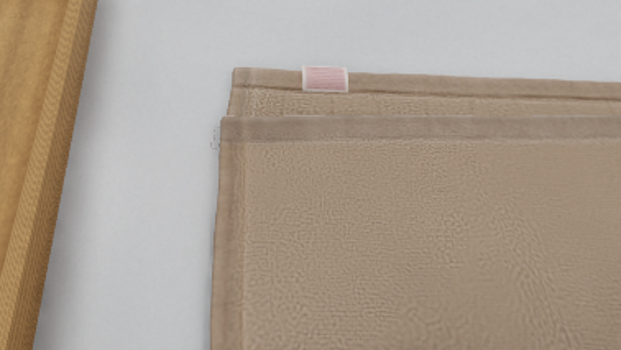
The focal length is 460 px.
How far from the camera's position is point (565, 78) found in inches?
13.02

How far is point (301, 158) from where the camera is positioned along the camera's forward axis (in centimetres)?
24.8

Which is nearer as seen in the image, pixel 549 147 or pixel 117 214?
pixel 117 214

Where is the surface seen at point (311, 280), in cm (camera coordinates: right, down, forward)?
(-0.1, 4.7, 20.6)

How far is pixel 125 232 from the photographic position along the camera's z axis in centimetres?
20.9

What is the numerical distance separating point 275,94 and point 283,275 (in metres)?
0.117

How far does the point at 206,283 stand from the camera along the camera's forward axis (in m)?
0.201

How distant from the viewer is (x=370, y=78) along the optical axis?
29.7cm

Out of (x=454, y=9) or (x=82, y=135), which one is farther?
(x=454, y=9)

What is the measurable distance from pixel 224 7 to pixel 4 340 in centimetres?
25.8

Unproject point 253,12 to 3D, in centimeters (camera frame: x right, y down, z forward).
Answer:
(-4.2, -11.4, 32.8)

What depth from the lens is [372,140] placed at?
0.264 metres

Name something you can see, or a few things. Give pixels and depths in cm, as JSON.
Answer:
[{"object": "wooden tray wall", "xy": [30, 240], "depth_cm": 17.3}]

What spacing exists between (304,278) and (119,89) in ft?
0.525

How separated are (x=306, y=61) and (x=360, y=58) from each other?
0.036m

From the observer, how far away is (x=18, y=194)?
20.2 cm

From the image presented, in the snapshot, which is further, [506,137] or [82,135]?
[506,137]

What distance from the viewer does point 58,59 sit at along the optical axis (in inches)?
9.31
